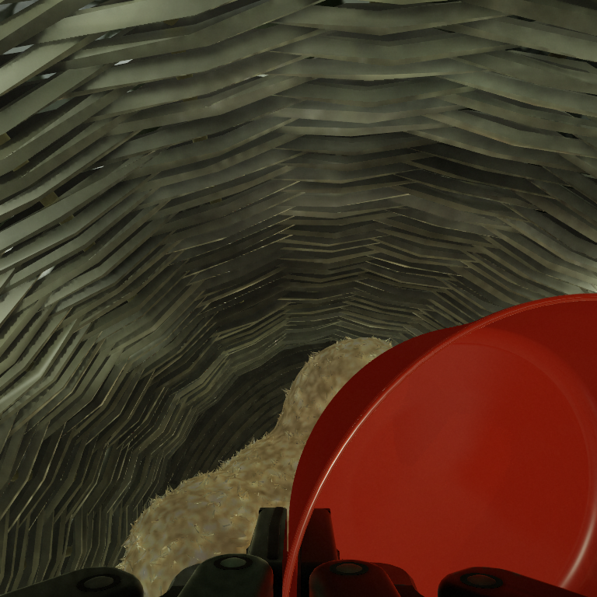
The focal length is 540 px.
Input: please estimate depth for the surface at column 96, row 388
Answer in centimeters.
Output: 16cm
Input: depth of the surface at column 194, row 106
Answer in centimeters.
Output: 10cm
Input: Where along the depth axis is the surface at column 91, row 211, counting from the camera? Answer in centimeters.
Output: 11cm
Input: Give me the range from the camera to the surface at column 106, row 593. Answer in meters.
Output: 0.07m
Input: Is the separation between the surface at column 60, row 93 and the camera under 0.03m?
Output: no
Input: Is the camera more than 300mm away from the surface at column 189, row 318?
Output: no
